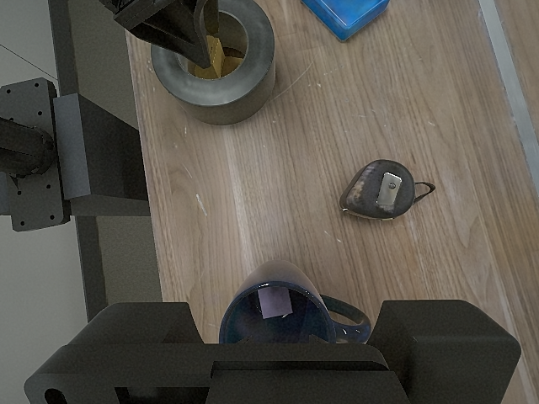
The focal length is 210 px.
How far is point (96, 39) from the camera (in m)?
1.275
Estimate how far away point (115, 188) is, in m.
0.319
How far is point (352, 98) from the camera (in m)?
0.264
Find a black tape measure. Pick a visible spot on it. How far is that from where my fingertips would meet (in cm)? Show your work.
Where the fingertips would meet: at (281, 340), depth ≈ 14.0 cm
Black tape measure: at (372, 199), depth ≈ 21.8 cm
Ahead = object depth - fingertip depth = 21.8 - 14.0 = 7.8 cm
Right of the fingertips ≈ 9.8 cm
Down from the fingertips ≈ -9.5 cm
Distance = sqrt(ahead^2 + right^2 + down^2) = sqrt(7.8^2 + 9.8^2 + (-9.5)^2) = 15.7 cm
